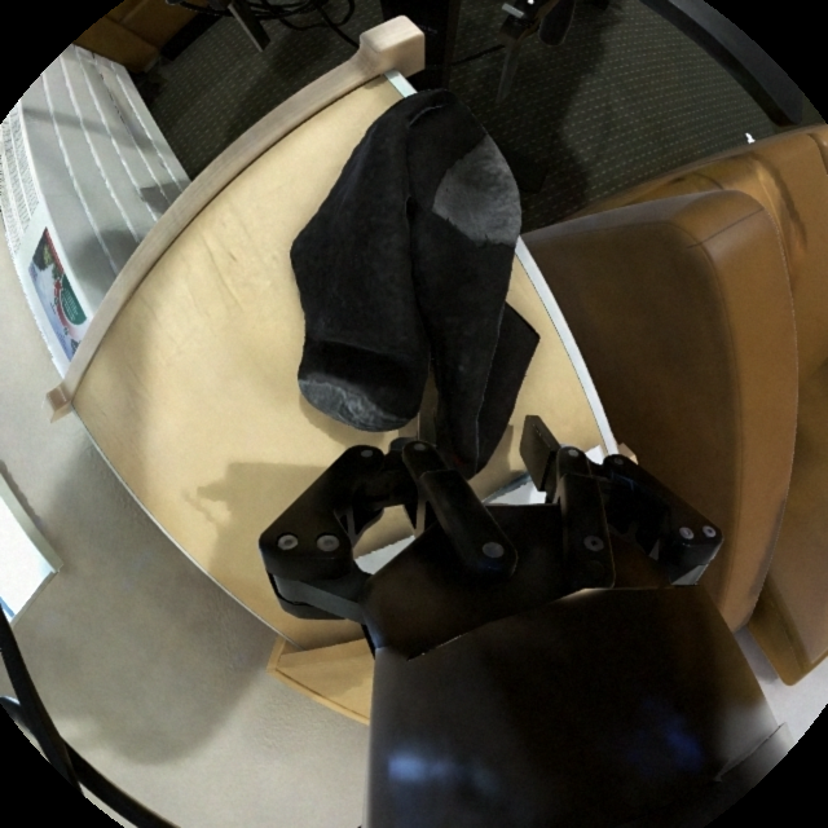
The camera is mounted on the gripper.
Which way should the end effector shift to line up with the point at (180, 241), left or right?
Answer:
left
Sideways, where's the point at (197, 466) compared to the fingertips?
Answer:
18.4 cm left
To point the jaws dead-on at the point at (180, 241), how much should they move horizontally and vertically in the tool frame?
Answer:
16.7 cm left, 10.5 cm up
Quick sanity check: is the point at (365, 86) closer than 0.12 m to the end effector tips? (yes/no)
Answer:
no
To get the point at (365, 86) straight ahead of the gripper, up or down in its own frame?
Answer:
up
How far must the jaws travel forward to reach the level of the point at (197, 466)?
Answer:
1.8 cm
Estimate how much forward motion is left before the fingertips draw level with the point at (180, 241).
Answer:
1.9 cm
